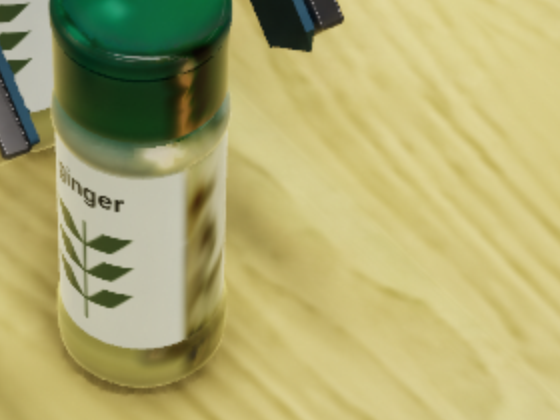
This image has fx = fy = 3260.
Report the depth value at pixel x=19, y=143. Answer: approximately 24.1 inches
Camera distance of pixel x=29, y=61? Answer: approximately 27.8 inches
Is pixel x=91, y=205 nearer than 10 inches to the camera or not? Answer yes or no. Answer: no
does pixel x=119, y=321 exceed 10 inches in distance from the camera
Answer yes or no. Answer: yes
For this image, determine the depth of pixel x=129, y=165. Answer: approximately 24.9 inches
What is the depth value of pixel x=331, y=23? Answer: approximately 25.1 inches
Pixel x=221, y=171 — depth? Answer: approximately 25.6 inches
Between pixel x=221, y=171 and pixel x=91, y=205, what's the distance? Answer: approximately 1.1 inches
